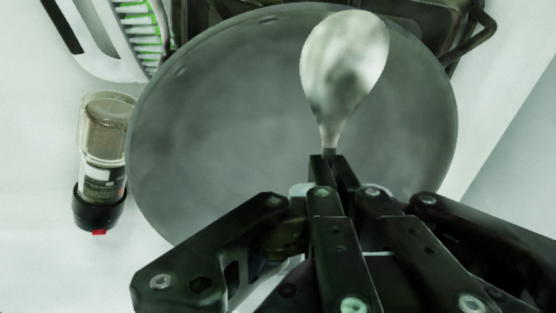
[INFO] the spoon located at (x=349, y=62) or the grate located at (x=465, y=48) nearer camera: spoon
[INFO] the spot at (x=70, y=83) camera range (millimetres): 250
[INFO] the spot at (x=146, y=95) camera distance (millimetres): 173
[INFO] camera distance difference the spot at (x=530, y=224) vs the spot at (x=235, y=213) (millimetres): 204
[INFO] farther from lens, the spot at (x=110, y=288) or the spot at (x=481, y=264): spot at (x=110, y=288)
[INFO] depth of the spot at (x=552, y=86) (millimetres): 303
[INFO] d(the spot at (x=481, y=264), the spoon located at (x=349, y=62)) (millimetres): 87
